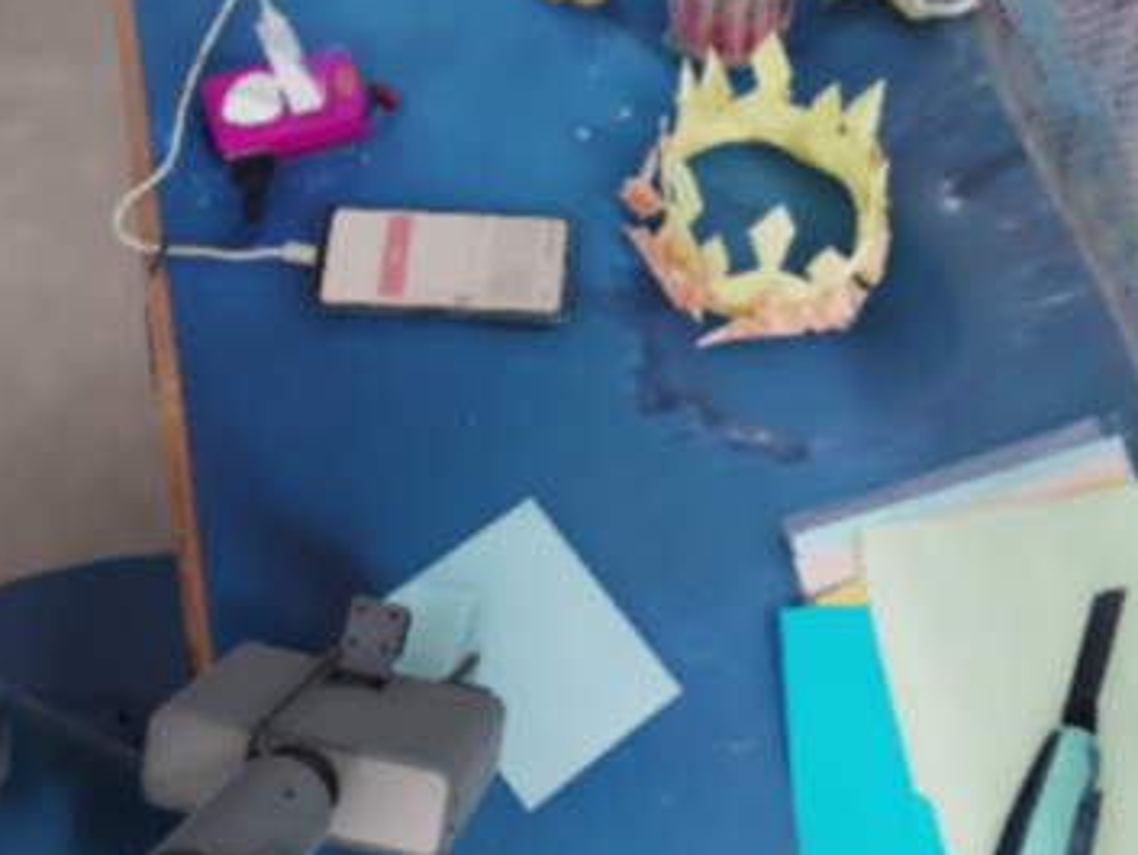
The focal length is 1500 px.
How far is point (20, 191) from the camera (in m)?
1.83
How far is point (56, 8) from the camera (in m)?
1.96
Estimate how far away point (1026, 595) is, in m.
0.88
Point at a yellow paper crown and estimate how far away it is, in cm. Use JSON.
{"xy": [833, 288], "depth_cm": 92.9}
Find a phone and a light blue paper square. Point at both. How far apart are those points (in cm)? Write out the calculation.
Phone: pixel (530, 256), depth: about 96.8 cm
Light blue paper square: pixel (552, 679), depth: about 85.2 cm
Offset across the image: about 24.7 cm
Depth offset = 96.8 - 85.2 = 11.6 cm
Distance = sqrt(offset across the image^2 + depth offset^2) = sqrt(24.7^2 + 11.6^2) = 27.3 cm
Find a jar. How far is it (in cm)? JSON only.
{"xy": [733, 8], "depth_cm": 98.5}
